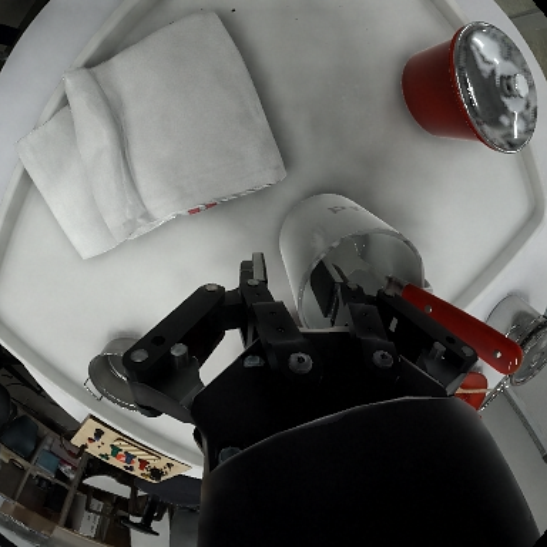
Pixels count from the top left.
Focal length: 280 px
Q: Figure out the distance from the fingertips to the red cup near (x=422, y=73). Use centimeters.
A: 17.9 cm
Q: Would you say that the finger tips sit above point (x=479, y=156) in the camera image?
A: No
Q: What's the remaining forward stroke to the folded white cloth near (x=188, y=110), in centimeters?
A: 4.9 cm
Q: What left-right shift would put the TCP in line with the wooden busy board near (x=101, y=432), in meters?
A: 0.242 m to the left
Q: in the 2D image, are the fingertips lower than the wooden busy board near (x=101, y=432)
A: No
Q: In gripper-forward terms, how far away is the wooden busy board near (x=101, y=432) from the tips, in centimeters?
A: 4.6 cm
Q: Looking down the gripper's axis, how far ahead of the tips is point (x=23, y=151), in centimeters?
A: 4.5 cm
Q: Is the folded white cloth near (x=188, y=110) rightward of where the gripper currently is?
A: No
